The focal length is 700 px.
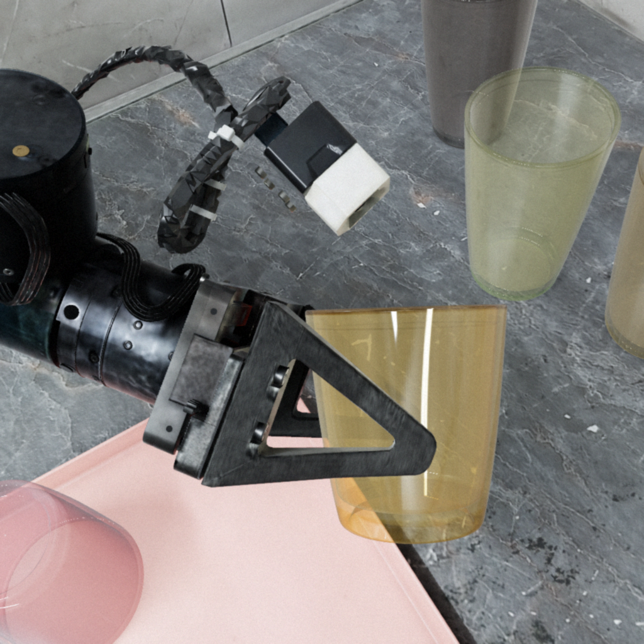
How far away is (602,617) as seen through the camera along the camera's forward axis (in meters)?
0.37

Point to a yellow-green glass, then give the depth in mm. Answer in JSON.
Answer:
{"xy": [527, 135], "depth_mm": 452}

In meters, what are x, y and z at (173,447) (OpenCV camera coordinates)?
(-0.054, 0.046, 0.257)

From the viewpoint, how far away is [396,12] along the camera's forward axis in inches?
27.62

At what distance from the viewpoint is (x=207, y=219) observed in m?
0.30

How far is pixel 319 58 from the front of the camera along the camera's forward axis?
67.4 centimetres

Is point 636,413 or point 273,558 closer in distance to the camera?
point 273,558

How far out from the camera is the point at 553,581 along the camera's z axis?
1.264 feet

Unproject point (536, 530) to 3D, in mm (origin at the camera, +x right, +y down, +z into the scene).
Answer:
(123, 119, 402)

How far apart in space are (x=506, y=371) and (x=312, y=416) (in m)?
0.17

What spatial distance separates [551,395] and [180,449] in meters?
0.28

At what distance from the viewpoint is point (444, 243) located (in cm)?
52.8

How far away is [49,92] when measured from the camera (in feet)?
0.82

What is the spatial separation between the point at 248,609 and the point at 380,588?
7.4cm

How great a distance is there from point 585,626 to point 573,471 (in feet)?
0.28

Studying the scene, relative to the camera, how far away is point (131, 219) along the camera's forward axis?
58.0 centimetres

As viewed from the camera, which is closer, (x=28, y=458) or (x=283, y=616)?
(x=283, y=616)

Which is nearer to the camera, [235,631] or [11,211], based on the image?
[11,211]
